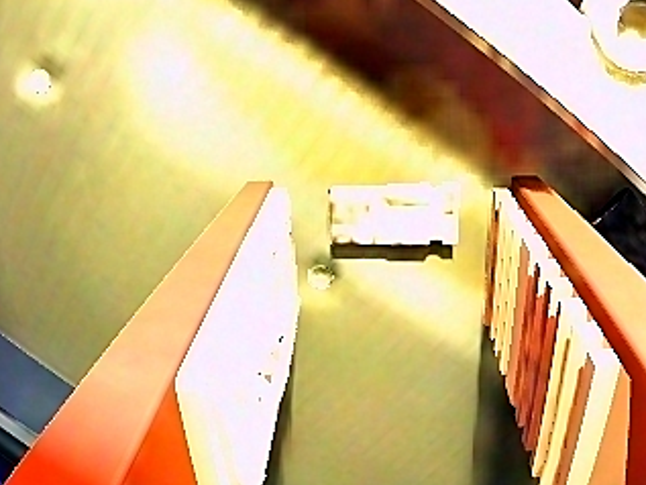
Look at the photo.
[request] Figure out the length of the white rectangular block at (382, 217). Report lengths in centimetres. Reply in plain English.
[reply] Roughly 1.7 centimetres.
